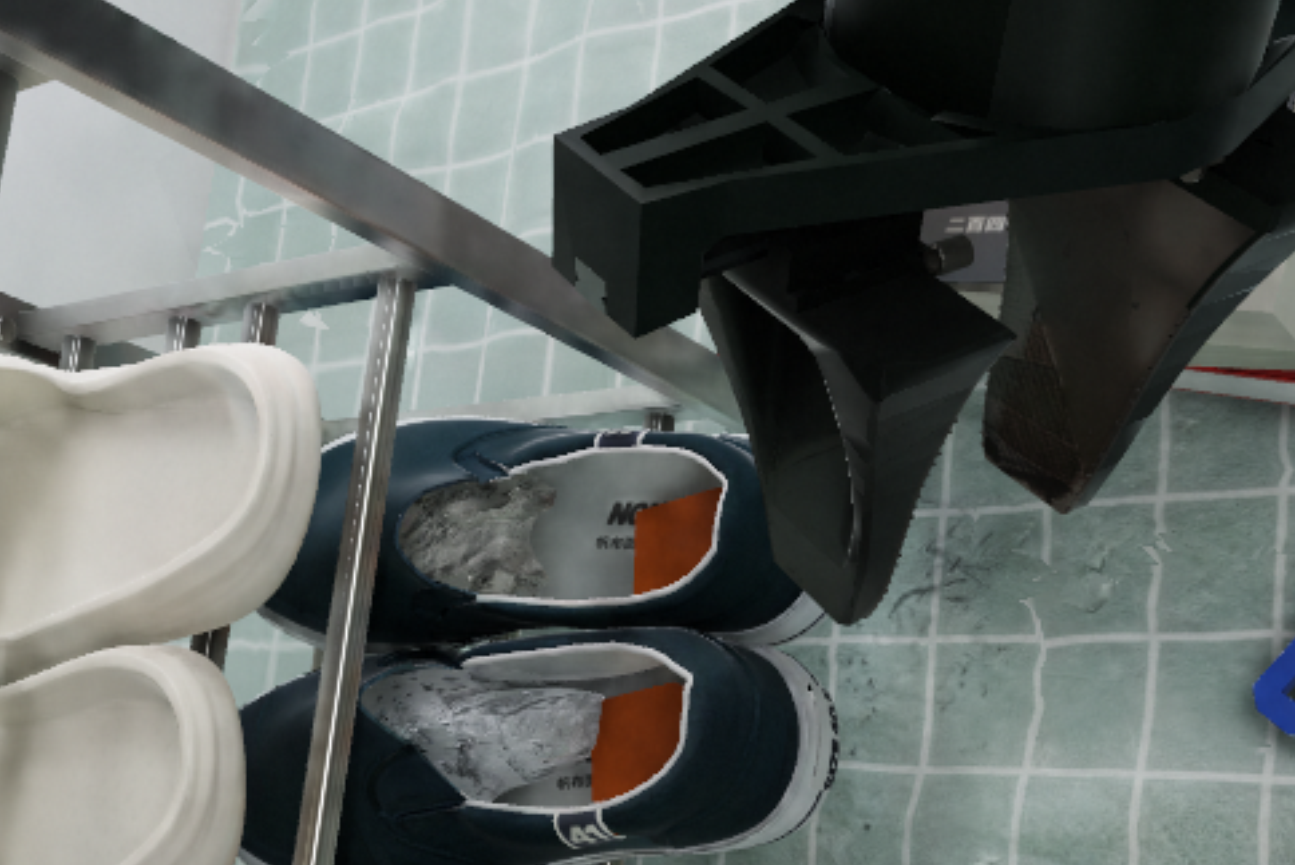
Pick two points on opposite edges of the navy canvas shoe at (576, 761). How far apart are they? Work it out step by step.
Real size ≈ 8.1 cm
Opposite edges: (562, 632), (588, 864)
Apparent size = √((588 - 562)² + (864 - 632)²) = 233 px
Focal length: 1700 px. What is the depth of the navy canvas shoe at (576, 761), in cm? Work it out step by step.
Depth = focal length · real size / apparent size = 1700 · 8.1 / 233 = 59.1 cm
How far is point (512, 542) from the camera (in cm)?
60.9
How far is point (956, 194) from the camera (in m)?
0.209
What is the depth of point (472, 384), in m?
0.782
